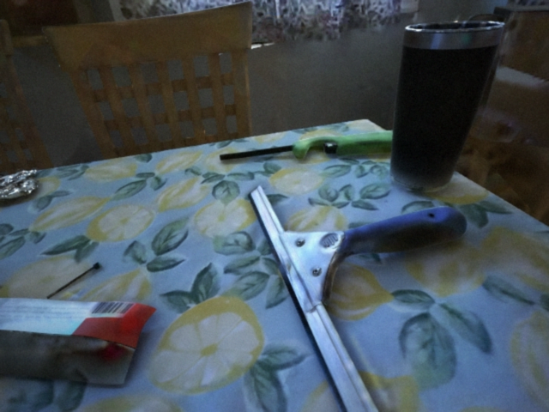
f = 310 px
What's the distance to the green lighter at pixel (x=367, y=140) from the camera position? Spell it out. Four hundred seventy-two millimetres
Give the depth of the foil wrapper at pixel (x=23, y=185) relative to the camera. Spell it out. Four hundred thirty-six millimetres
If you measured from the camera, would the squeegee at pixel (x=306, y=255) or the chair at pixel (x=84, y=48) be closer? The squeegee
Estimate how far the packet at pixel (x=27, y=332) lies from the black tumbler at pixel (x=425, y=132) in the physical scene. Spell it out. Three hundred ninety-three millimetres
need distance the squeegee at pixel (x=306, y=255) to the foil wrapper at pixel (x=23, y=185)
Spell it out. Four hundred twenty-five millimetres
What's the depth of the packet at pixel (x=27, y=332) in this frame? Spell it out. Two hundred twenty-three millimetres
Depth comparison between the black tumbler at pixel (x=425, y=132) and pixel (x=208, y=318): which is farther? The black tumbler at pixel (x=425, y=132)
